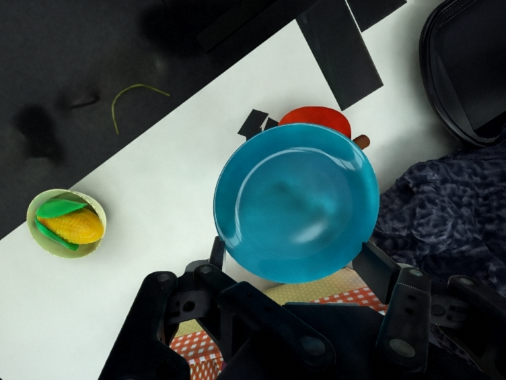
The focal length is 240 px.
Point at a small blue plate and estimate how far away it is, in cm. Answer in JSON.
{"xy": [311, 185], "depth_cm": 14.6}
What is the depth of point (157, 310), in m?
0.085
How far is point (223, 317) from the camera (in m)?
0.094
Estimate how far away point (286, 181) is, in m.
0.145
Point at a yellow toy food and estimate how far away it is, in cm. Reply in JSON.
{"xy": [85, 226], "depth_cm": 24.6}
